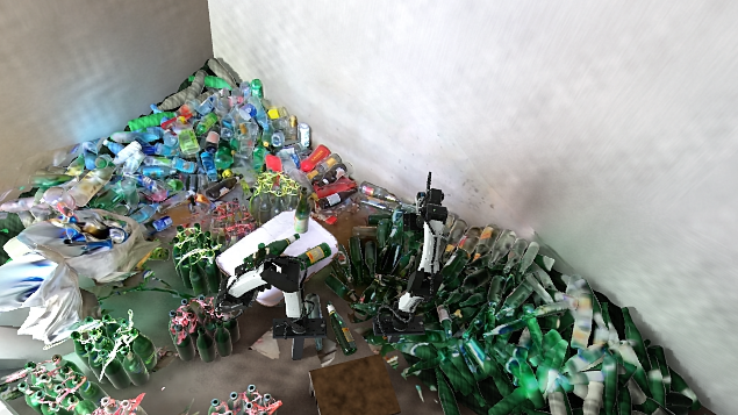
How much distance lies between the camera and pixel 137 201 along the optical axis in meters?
2.30

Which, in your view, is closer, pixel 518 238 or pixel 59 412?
pixel 59 412

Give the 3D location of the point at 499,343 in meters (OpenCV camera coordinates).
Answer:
(0.550, 0.575, 1.997)

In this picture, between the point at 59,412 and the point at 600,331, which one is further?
the point at 600,331

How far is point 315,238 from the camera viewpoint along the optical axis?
2.14 metres

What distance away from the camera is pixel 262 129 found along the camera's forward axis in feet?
9.07

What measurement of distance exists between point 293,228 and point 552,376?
1283 mm

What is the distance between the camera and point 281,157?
269.6 cm

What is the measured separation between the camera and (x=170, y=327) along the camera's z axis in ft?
6.11

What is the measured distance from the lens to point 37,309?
157.4 cm

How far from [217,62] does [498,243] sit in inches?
72.37

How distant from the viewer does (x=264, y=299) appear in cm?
190.2

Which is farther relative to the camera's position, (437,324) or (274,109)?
(274,109)

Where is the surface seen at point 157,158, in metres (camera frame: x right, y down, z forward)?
(-1.071, -0.246, 2.411)

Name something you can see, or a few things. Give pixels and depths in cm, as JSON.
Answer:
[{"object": "big white sack", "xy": [16, 328], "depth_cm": 164.9}, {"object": "low stool", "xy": [360, 390], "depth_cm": 179.4}]

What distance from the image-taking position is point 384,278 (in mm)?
2249

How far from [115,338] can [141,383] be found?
0.27m

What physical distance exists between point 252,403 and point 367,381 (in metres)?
0.45
